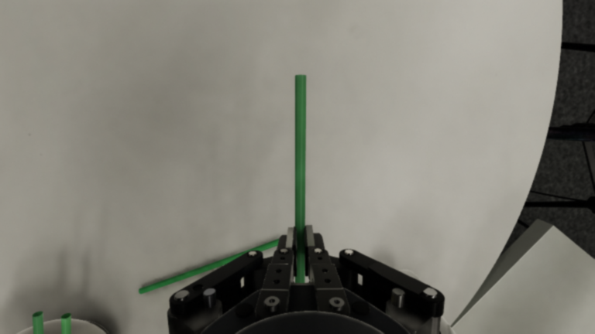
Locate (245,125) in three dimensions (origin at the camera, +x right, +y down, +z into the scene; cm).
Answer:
(-6.6, -5.2, 32.6)

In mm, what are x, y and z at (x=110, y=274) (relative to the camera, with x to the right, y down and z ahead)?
(-262, 151, 363)

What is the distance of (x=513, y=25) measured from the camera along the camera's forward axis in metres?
0.30

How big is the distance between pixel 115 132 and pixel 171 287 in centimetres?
22.5

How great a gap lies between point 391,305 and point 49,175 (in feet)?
1.41

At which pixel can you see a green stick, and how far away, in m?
(299, 135), 0.186 m

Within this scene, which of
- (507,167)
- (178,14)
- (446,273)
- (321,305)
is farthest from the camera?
(446,273)

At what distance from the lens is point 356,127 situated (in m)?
0.33

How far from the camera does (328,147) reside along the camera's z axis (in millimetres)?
330

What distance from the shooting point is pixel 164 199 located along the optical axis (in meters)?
0.34

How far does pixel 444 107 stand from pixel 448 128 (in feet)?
0.09

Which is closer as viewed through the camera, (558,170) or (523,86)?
(523,86)

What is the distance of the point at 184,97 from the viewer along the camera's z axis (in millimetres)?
319

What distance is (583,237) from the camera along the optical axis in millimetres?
1138

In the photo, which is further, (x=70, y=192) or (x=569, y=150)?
(x=569, y=150)

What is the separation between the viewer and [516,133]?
0.33m

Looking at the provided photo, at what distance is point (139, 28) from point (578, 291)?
68.1cm

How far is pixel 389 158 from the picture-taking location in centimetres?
33.3
